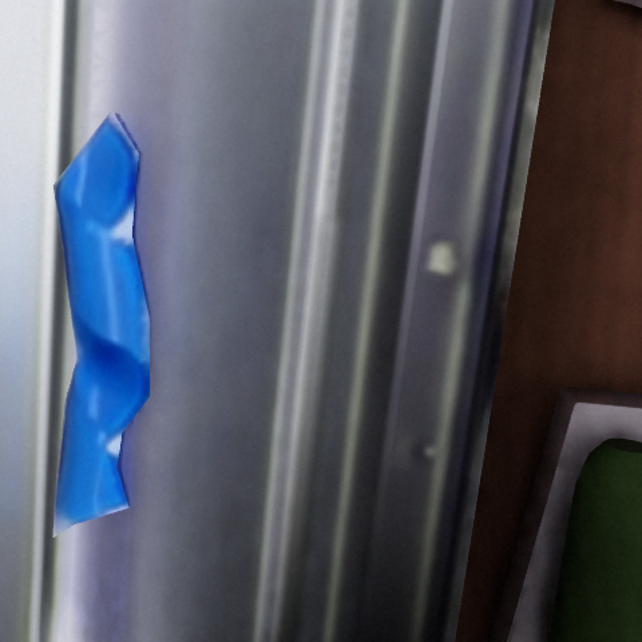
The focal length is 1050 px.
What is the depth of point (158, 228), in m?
0.134
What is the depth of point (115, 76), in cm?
13.3
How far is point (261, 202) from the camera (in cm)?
12.1
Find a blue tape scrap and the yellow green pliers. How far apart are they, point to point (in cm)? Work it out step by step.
Blue tape scrap: pixel (96, 310), depth ≈ 13.7 cm
Yellow green pliers: pixel (602, 546), depth ≈ 19.3 cm
Offset in the image plane ≈ 9.0 cm
Depth offset = 19.3 - 13.7 = 5.6 cm
Total distance = sqrt(offset in the image plane^2 + depth offset^2) = sqrt(9.0^2 + 5.6^2) = 10.6 cm
